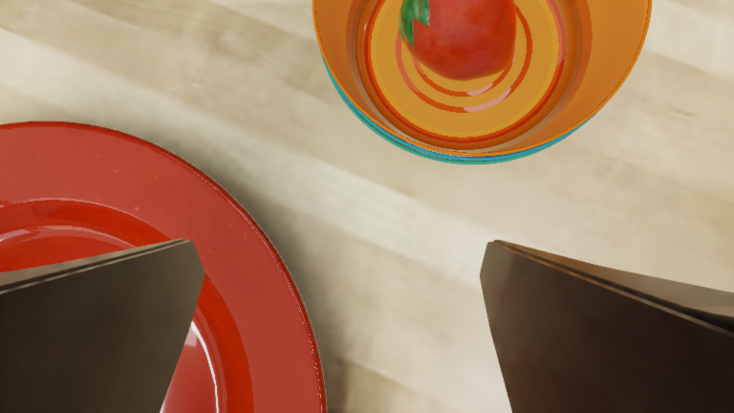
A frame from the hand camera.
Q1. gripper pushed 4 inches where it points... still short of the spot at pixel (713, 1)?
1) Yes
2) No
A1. 1

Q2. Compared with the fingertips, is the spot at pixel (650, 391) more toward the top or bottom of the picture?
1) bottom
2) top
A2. 1

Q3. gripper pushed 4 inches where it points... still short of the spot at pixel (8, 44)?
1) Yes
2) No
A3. 1

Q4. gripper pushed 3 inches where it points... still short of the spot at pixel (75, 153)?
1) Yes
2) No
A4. 1

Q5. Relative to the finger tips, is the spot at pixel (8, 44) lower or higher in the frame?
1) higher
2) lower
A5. 1

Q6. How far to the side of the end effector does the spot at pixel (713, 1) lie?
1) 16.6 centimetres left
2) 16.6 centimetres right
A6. 2

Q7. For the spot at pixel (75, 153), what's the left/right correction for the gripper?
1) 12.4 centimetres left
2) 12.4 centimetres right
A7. 1

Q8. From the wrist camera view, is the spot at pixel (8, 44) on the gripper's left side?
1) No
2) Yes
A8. 2

